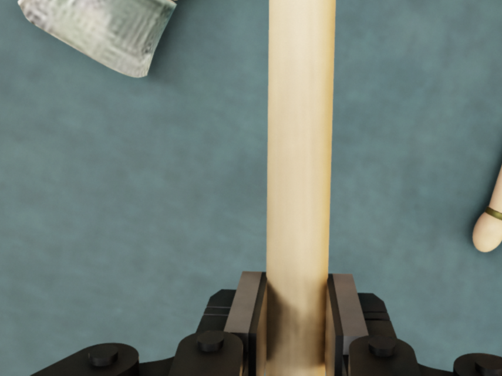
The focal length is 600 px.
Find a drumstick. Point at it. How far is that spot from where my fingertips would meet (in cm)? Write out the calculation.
Where the fingertips would meet: at (296, 319), depth ≈ 14.9 cm
Drumstick: at (293, 51), depth ≈ 13.3 cm
Forward = object depth − fingertip depth = 13.3 − 14.9 = -1.6 cm
Right of the fingertips ≈ -0.1 cm
Down from the fingertips ≈ -6.4 cm
Total distance = √(forward² + right² + down²) = √((-1.6)² + (-0.1)² + (-6.4)²) = 6.6 cm
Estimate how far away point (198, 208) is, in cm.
28.7
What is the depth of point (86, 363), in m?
0.104
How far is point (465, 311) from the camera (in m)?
0.296
